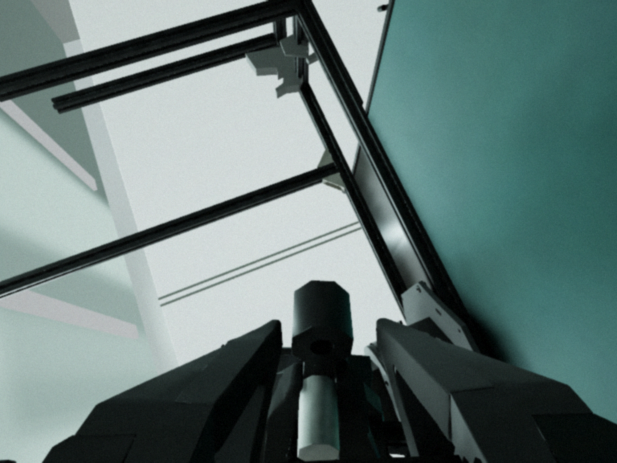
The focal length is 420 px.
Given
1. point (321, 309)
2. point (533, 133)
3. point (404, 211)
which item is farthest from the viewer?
point (404, 211)

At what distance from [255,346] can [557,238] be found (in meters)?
0.235

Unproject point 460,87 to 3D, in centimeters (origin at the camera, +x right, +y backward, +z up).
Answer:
(11.6, -31.7, 10.9)

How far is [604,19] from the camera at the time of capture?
190 mm

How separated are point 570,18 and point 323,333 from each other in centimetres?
19.8

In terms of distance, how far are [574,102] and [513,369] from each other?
7.42 inches

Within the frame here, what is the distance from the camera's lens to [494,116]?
0.956ft

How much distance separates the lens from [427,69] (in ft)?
1.159

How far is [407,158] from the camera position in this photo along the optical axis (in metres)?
0.459

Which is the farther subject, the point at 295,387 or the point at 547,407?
the point at 295,387

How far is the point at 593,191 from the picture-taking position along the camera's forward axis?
0.232 metres

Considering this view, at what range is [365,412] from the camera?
16.9cm

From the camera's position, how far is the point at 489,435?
0.246ft

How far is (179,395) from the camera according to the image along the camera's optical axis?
9.1cm

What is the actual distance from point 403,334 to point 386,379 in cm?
33.4

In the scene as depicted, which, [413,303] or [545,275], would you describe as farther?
[413,303]

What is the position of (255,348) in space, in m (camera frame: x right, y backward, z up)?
(-0.015, -0.124, -0.034)
